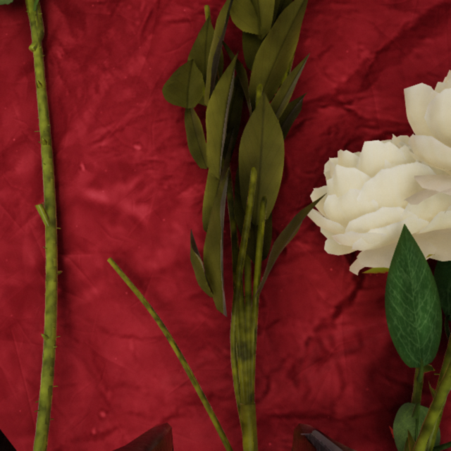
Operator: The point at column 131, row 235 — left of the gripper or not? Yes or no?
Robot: yes
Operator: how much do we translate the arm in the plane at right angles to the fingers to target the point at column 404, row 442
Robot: right: 0.058 meters, down: 0.037 meters
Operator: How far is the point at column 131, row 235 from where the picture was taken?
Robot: 0.216 meters
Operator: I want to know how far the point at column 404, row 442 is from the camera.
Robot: 0.171 meters
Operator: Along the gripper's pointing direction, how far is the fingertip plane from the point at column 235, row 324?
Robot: 0.045 meters
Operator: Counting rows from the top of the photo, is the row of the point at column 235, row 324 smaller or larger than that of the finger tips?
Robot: smaller
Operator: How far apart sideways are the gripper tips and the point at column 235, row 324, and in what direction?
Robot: right: 0.002 meters
